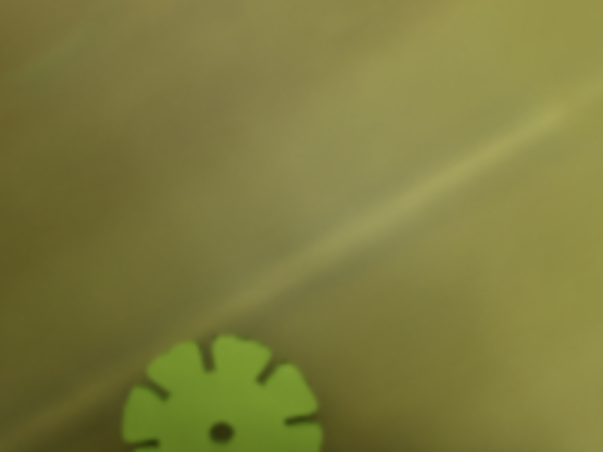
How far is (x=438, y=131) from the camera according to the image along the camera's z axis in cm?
8.3

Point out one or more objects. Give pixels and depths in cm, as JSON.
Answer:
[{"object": "green snowflake block", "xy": [239, 357], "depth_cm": 8.1}]

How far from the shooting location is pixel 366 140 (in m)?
0.082

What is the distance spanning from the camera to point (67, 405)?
3.18 inches

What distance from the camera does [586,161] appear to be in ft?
0.285

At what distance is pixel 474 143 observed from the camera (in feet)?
0.277

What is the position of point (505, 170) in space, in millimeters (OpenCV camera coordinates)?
(31, -9, 85)

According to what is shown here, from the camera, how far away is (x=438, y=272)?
8.6cm

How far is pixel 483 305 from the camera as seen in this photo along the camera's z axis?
3.44 inches

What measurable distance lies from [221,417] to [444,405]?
3.8 cm

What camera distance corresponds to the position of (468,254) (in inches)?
3.39

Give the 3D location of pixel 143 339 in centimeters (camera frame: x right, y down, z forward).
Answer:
(-2.7, 1.9, 8.1)

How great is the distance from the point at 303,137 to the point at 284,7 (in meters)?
0.020
